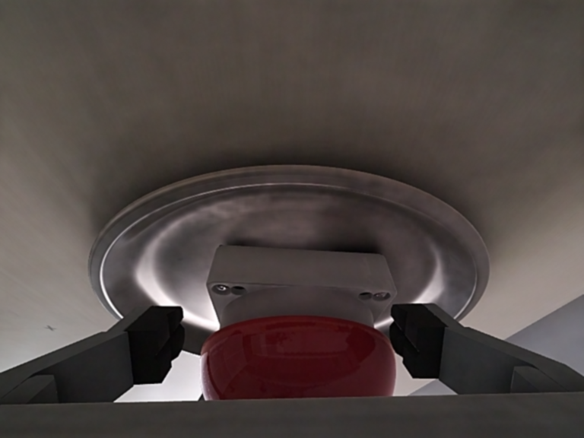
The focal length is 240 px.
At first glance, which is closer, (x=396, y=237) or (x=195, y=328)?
(x=396, y=237)

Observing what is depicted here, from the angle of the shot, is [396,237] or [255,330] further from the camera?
[396,237]

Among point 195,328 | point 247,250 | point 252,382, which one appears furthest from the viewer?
point 195,328

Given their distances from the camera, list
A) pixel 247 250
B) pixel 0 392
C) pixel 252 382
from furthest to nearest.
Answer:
1. pixel 247 250
2. pixel 252 382
3. pixel 0 392

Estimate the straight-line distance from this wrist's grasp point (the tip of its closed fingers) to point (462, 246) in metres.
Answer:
0.075

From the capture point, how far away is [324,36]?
0.060 m

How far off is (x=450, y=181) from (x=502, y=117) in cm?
2.5

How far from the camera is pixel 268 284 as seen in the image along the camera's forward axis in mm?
98

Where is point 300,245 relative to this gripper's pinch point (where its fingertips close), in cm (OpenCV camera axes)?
(0.6, -2.6, 2.6)

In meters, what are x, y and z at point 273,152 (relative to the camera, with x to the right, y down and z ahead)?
(-0.007, -0.023, 0.083)

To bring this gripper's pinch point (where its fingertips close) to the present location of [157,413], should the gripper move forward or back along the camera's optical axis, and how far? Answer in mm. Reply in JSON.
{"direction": "back", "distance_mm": 55}

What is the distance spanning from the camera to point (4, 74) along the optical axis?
66 mm

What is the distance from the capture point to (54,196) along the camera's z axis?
96 millimetres

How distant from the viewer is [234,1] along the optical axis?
0.056m

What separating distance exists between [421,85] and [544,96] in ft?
0.125

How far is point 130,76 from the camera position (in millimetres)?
66

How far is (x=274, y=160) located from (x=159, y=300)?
126 mm

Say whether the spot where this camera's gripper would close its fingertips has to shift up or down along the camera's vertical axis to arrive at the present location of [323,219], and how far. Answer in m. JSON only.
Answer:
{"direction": "up", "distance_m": 0.038}

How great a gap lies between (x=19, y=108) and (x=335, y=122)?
0.320 ft

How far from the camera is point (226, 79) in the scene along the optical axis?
6.7 centimetres

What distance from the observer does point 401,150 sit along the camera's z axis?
82 mm

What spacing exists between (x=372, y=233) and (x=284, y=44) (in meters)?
0.082

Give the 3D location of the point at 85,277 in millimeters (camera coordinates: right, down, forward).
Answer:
(-120, 34, 137)

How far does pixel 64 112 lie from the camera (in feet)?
0.240

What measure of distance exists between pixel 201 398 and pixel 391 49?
18.8 centimetres

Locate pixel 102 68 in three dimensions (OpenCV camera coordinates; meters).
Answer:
(-0.052, -0.041, 0.065)

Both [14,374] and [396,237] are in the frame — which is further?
[396,237]
